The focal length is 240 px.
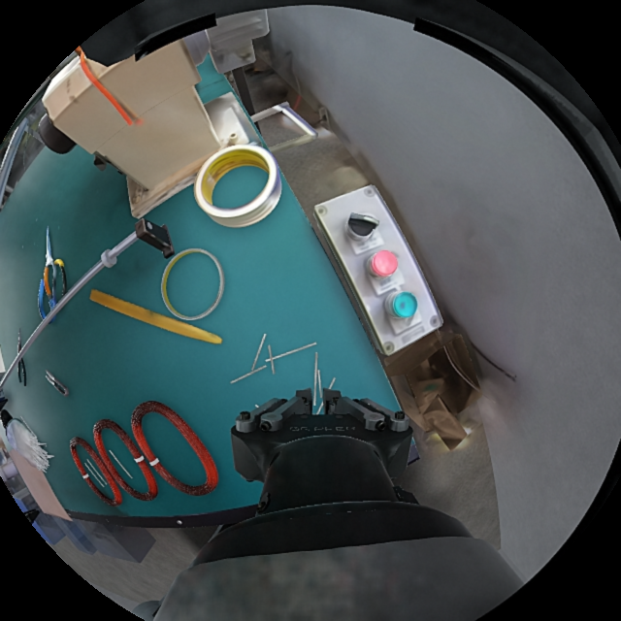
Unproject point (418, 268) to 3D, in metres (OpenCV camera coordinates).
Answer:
(0.115, -0.045, 0.237)

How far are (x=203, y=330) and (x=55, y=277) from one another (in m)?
0.335

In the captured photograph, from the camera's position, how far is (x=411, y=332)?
23.5 cm

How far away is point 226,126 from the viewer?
0.798ft

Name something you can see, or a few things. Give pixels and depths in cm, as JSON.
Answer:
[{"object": "tape roll", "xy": [234, 158], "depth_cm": 23.8}, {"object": "scissors", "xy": [44, 280], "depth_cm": 24.3}, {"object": "black selector switch", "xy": [360, 229], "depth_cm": 22.4}, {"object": "dark red oval ring", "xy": [147, 497], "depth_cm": 23.4}]

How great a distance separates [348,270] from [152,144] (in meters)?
0.257

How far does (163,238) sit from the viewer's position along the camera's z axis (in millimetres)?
235

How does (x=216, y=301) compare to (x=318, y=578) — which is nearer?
(x=318, y=578)

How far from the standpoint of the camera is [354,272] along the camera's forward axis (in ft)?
0.776

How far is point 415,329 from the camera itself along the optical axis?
9.25 inches

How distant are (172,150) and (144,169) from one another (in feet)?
0.134

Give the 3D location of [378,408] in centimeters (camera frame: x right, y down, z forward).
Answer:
(3.8, 5.4, 12.3)

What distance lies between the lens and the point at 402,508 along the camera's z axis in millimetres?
32

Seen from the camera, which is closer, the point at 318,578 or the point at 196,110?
the point at 318,578

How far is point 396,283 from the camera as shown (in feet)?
0.775

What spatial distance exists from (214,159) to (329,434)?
0.938 ft

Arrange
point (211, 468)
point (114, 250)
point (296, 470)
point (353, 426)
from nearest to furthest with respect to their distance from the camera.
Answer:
point (296, 470)
point (353, 426)
point (114, 250)
point (211, 468)

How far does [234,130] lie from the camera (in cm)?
24.3
